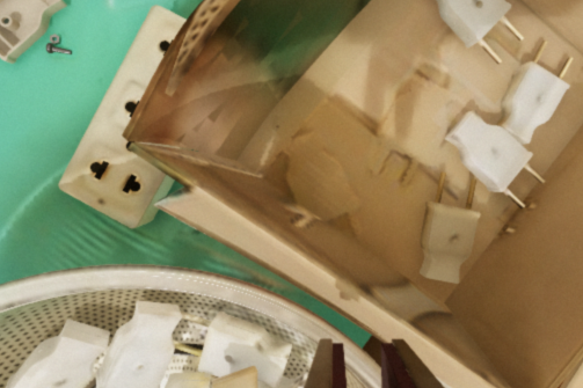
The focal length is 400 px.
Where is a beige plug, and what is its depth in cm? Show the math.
Location: (453, 242)
Opposite edges: (423, 222), (474, 233)
Size in pixels = √((474 - 423)² + (233 - 222)²) = 52 px
Real size ≈ 2.9 cm
Depth = focal length · real size / size in pixels = 400 · 2.9 / 52 = 22.3 cm
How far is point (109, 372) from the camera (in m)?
0.182
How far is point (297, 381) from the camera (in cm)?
20.6
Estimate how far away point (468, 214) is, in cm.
22.1
